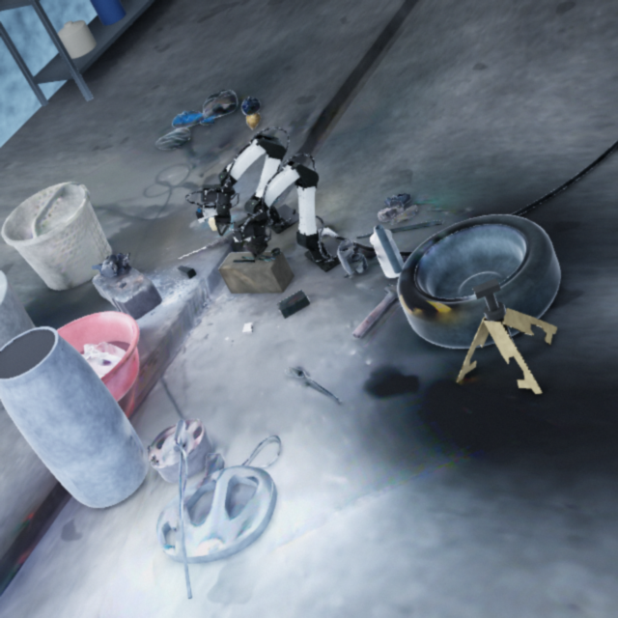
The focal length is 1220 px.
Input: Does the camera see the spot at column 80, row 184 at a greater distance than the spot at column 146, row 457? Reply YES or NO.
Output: YES
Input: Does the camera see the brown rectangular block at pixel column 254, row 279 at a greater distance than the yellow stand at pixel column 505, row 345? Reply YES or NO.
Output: YES
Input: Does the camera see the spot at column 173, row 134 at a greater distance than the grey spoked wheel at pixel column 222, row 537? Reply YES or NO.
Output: YES
